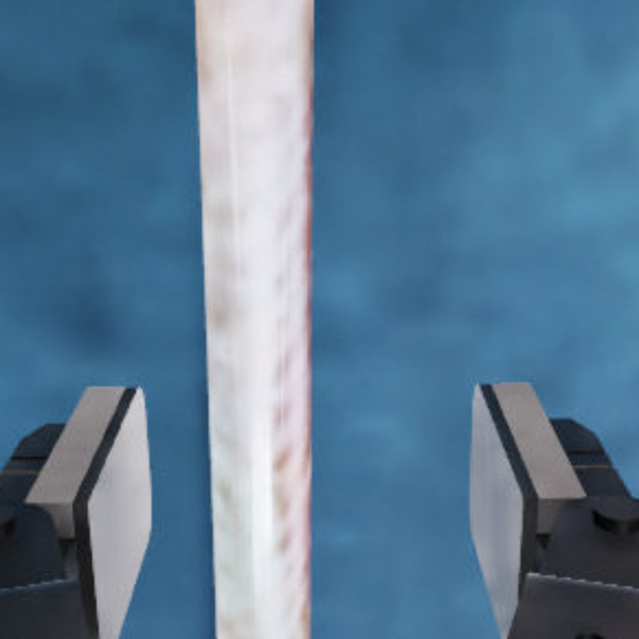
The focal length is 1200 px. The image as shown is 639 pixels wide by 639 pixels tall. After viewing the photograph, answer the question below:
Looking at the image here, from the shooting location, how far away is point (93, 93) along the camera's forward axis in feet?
0.55

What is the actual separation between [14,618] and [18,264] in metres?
0.09

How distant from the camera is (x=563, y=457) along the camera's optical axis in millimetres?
132

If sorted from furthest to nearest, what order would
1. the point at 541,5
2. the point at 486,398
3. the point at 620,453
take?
1. the point at 620,453
2. the point at 541,5
3. the point at 486,398

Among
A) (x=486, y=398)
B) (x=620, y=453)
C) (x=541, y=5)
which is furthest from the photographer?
(x=620, y=453)

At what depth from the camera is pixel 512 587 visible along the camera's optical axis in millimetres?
129

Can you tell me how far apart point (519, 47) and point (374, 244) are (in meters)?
0.04

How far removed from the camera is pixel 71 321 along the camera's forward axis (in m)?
0.18

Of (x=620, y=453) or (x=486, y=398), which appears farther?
(x=620, y=453)

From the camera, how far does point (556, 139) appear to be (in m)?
0.18

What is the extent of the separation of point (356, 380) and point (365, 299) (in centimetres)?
1.3

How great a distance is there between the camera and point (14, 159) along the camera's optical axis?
0.558 feet

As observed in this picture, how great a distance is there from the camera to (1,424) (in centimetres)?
18.3

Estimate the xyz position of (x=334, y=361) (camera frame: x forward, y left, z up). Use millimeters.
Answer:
(187, -2, -6)

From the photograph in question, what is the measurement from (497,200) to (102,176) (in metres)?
0.06

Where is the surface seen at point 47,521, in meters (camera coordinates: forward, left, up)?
(0.117, 0.027, -0.020)

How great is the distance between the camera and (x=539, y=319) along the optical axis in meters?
0.19

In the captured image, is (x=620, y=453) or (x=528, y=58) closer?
(x=528, y=58)

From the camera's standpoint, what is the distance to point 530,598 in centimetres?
9.3

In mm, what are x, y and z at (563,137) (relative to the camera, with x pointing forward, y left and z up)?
(179, -36, 27)

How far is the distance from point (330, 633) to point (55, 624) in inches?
4.71

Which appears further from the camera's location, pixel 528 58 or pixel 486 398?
pixel 528 58
